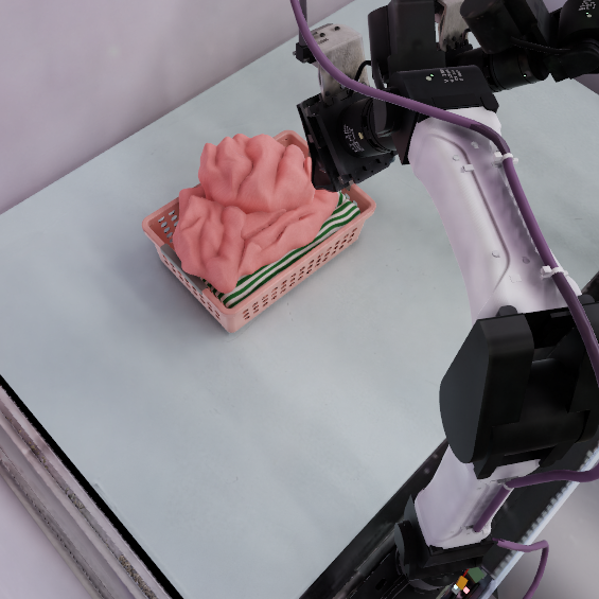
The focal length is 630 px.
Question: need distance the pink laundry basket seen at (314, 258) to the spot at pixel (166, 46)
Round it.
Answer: That's roughly 43 centimeters.

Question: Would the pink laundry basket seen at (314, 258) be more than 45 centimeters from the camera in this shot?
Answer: yes

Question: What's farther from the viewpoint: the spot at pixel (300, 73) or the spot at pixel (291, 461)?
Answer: The spot at pixel (300, 73) is farther.

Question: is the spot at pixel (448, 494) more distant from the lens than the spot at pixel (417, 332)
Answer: no

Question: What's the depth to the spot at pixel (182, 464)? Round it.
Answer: Roughly 81 centimeters from the viewpoint.

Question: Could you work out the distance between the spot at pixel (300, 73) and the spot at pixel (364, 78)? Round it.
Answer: Estimated: 54 centimeters.

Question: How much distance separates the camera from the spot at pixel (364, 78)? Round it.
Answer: It's 66 centimeters away.

